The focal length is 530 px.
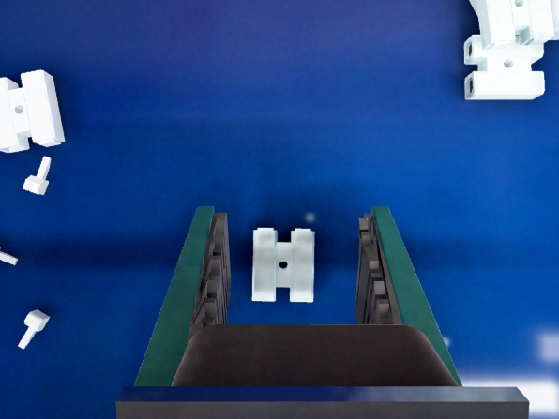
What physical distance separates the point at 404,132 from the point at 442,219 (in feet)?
0.094

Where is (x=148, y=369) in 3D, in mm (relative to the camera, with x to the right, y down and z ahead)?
(-22, 27, 91)

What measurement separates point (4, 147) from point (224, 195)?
0.064 meters

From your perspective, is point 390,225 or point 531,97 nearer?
point 390,225

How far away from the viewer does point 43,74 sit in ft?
0.506

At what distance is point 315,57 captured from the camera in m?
0.161

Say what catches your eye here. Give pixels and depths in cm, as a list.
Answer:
- white h-shaped block (302, 252): 15.2 cm
- small white insert (31, 186): 15.6 cm

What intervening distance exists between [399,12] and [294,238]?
3.00 inches

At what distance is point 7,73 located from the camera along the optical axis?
0.531ft

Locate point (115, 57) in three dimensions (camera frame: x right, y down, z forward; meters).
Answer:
(-0.050, -0.046, 0.162)

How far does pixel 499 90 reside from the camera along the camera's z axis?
152 mm

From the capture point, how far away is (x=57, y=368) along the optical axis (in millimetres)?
159

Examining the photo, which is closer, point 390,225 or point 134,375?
point 390,225

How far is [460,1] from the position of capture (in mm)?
162

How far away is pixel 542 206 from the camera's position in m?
0.160

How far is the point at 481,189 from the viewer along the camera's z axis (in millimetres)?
160
